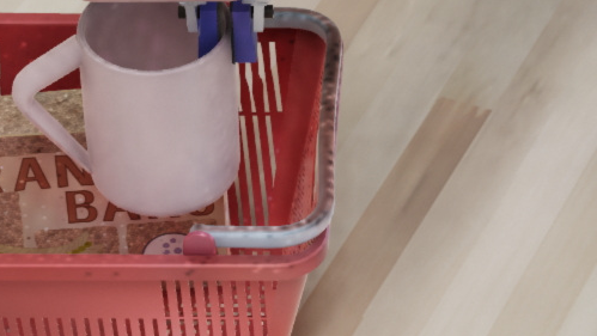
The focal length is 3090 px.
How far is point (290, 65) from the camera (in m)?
1.694
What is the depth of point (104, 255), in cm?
154.8
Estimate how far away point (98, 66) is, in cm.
150.6
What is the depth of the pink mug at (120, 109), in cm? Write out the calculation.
True size ≈ 10.8 cm
Opposite edges: (20, 111), (237, 107)
Size in the image = √((237 − 20)² + (111 − 107)²) = 217 px
Distance = focal length × true size / size in the image = 3090 × 10.8 / 217 = 153.8 cm
